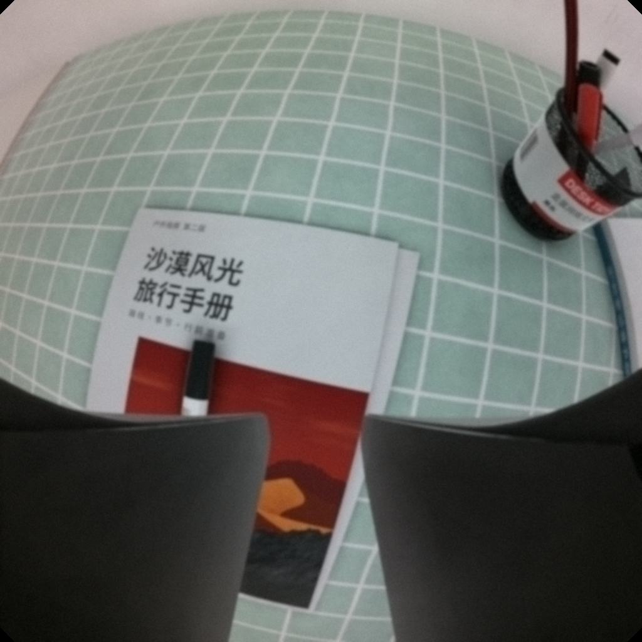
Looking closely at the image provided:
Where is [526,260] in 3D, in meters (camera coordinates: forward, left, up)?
(0.194, -0.157, 0.046)

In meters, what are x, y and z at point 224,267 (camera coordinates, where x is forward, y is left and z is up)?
(0.197, 0.065, 0.036)

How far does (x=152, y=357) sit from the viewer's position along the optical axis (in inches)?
7.50

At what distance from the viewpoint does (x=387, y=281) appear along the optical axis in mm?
191

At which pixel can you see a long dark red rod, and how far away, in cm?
(570, 88), 9.9 cm

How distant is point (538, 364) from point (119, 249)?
336mm

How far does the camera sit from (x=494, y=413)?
0.180 meters

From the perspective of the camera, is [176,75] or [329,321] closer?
[329,321]

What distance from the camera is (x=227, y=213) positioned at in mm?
207

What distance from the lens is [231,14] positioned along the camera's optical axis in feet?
0.837

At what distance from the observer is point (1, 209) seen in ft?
0.759

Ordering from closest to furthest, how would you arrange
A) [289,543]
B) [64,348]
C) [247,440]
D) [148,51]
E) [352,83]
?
[247,440] < [289,543] < [64,348] < [352,83] < [148,51]

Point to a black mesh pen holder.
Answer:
[540,192]

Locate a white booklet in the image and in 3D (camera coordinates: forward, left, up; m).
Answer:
(399, 316), at (0.190, -0.049, 0.003)

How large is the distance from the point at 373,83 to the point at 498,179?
14.3cm

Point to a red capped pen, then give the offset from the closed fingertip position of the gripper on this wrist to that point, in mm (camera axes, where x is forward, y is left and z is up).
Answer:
(585, 116), offset (3, -138, 136)

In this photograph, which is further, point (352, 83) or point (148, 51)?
point (148, 51)

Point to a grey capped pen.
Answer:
(604, 147)

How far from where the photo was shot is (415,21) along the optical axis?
24.0 centimetres

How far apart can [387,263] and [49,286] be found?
0.302 metres

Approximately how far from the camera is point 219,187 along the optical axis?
211 millimetres

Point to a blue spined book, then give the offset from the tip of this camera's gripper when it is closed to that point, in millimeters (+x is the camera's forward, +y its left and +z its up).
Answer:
(625, 345), offset (87, -270, 10)

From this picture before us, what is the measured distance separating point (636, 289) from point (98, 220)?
1.588 feet
